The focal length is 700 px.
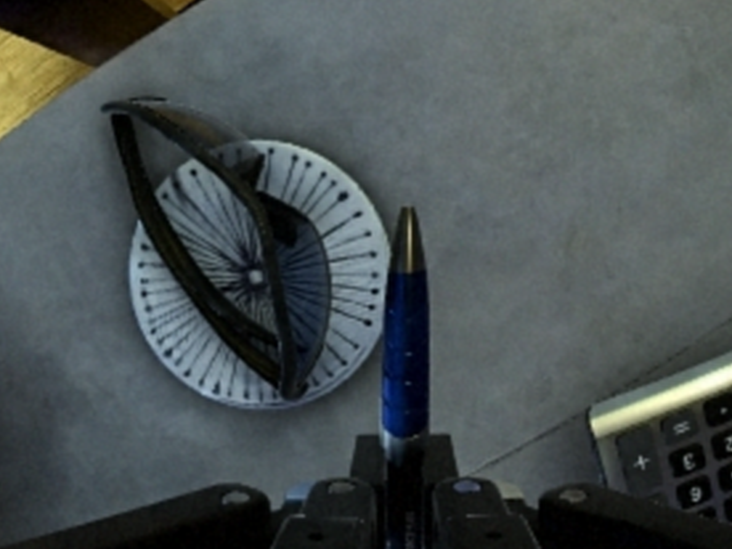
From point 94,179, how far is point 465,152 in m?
0.151

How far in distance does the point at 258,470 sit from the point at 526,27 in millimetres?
209

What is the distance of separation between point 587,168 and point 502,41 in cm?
6.0

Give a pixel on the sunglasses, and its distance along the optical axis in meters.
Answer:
(277,218), 0.232 meters

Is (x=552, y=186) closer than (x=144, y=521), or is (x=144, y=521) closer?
(x=144, y=521)

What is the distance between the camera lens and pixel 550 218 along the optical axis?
26.3cm

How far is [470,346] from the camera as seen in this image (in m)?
0.269

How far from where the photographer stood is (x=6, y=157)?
271mm

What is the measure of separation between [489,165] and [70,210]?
0.172 meters

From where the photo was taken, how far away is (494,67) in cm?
25.8

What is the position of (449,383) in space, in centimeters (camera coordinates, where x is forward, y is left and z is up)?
(27.1, -3.3, -4.3)

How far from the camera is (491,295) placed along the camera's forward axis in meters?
0.267

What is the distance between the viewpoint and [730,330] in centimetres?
26.3

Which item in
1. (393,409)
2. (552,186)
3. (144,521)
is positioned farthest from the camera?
(552,186)

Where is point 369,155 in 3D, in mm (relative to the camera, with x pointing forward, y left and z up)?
(264, -1, 46)

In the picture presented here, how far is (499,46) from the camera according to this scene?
0.844 feet

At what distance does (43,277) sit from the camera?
275 millimetres
